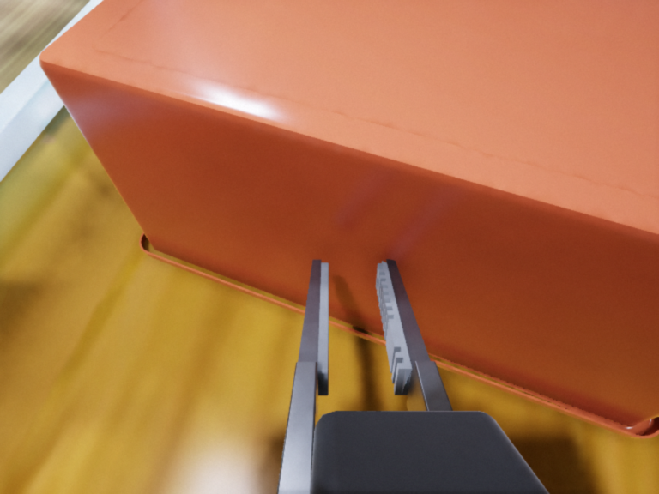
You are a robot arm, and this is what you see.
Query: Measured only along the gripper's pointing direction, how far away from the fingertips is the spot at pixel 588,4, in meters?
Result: Looks like 0.052 meters.
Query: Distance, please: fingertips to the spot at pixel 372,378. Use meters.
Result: approx 0.086 meters
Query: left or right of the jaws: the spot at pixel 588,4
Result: Right, as far as I can tell.
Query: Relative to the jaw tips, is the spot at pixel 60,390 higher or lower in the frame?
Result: In the frame, the spot at pixel 60,390 appears lower than the jaw tips.
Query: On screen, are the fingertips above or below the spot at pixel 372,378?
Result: In the photo, the fingertips are above the spot at pixel 372,378.
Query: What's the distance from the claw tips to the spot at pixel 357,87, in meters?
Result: 0.071 meters from the fingertips.
